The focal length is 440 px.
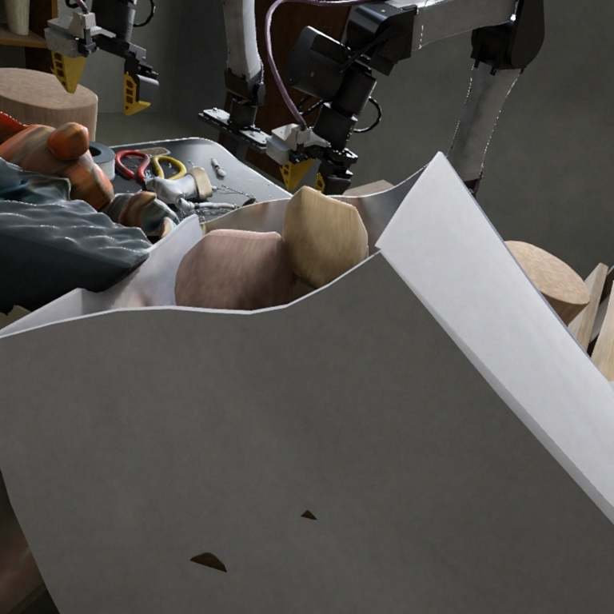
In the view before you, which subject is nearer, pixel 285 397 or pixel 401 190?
pixel 285 397

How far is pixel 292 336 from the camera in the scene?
25.2cm

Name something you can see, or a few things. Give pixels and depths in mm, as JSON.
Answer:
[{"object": "tan block", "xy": [308, 239], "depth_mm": 382}]

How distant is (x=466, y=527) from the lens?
0.23 metres

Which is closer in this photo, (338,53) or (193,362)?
(193,362)

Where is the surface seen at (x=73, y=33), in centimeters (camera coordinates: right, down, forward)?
(-30.8, -35.9, 57.9)

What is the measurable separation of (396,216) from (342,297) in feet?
0.21

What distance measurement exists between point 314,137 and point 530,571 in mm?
558

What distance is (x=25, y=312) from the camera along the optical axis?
32.0 cm

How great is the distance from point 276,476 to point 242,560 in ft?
0.19

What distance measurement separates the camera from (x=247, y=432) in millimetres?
267

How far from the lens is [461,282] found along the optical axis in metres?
0.27

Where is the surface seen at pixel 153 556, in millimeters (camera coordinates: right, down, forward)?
(-96, 157, 277)

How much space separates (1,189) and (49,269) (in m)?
0.16

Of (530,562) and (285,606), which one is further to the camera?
(285,606)

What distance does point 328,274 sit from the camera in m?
0.38

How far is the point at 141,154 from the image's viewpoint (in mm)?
835

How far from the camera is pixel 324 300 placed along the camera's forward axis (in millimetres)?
240
